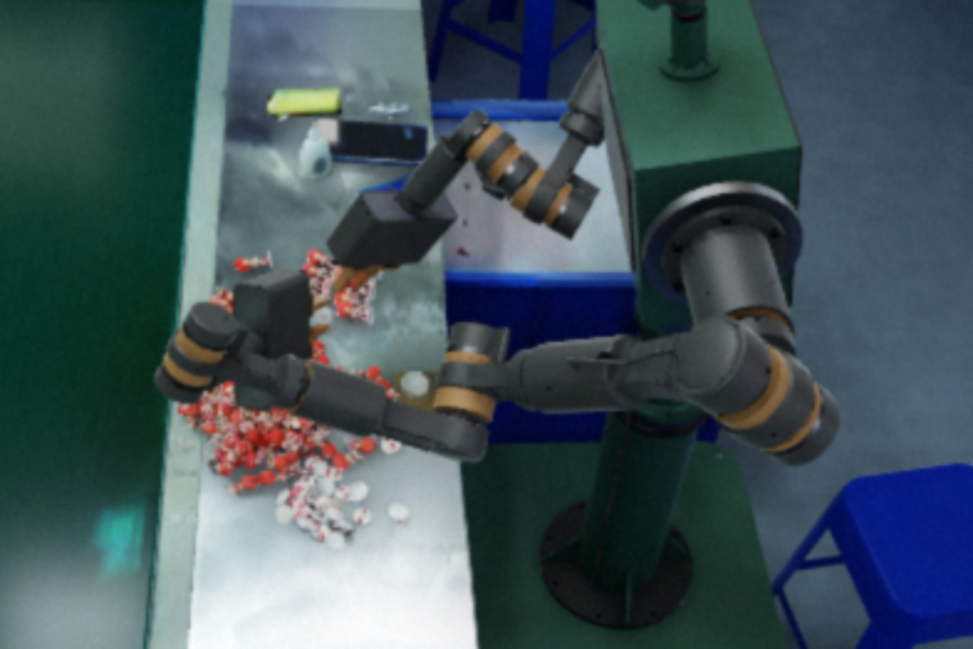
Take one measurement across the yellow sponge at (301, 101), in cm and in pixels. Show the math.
True size ≈ 11.4 cm
Opposite edges: (267, 101), (341, 101)
Apparent size = 341 - 267 = 74 px
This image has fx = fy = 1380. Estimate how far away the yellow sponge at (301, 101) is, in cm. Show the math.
Distance = focal length × true size / apparent size = 1380 × 11.4 / 74 = 212.6 cm
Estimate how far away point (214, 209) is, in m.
1.98
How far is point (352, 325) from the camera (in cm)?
186.0
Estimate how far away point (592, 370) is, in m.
1.34
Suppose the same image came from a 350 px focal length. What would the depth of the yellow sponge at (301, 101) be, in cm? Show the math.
Distance = focal length × true size / apparent size = 350 × 11.4 / 74 = 53.9 cm
